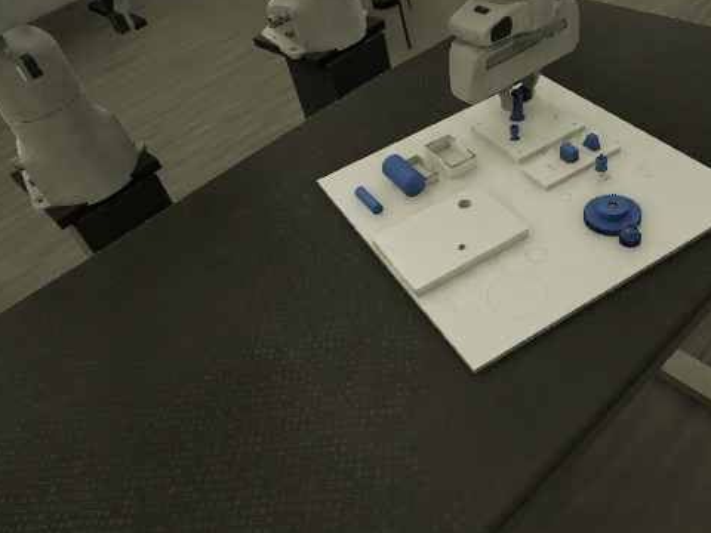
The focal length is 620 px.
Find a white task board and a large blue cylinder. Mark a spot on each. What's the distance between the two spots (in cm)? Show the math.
White task board: at (514, 259), depth ≈ 68.7 cm
Large blue cylinder: at (412, 185), depth ≈ 78.4 cm
Gap in the image plane ≈ 14.2 cm
Depth gap = 78.4 - 68.7 = 9.7 cm
Distance = sqrt(gap in the image plane^2 + depth gap^2) = sqrt(14.2^2 + 9.7^2) = 17.2 cm
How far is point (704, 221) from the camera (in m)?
0.68
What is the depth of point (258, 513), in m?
0.54
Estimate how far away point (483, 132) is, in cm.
85.4
